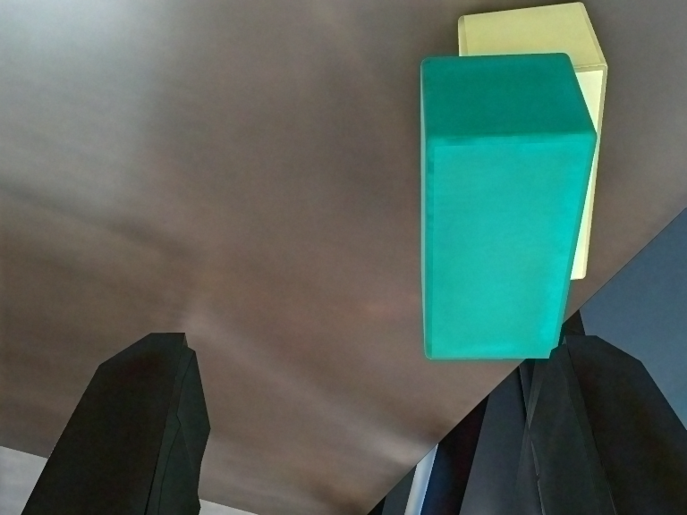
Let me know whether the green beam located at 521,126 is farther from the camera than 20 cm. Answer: No.
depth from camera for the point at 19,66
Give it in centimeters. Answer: 18.8
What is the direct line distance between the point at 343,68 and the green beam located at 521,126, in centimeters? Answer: 6.7
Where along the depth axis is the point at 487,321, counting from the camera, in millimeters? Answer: 161
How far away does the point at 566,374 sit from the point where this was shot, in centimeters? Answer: 10.4
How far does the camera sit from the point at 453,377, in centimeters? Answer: 26.7
